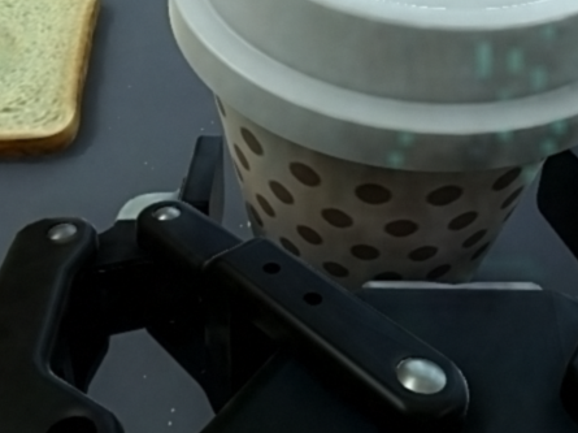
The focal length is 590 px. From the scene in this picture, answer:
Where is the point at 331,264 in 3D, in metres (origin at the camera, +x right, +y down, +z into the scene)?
(0.009, 0.009, 0.127)

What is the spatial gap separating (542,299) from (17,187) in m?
0.182

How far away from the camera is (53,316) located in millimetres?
90

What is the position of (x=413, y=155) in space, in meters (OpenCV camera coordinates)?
(0.017, -0.009, 0.083)

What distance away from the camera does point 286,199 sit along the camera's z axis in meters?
0.114

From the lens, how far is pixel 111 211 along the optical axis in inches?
8.23

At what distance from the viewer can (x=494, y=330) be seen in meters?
0.093

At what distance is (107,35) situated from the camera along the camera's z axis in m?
0.267

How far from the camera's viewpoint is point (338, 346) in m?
0.080

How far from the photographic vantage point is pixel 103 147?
0.226 meters

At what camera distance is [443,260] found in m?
0.125

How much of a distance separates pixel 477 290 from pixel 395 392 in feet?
0.111

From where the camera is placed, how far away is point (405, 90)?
0.081 meters

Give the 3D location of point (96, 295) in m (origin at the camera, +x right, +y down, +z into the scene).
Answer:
(-0.035, 0.014, 0.110)

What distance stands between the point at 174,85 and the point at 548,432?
0.676ft

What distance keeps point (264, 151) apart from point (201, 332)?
0.128ft

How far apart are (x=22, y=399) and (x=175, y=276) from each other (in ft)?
0.135
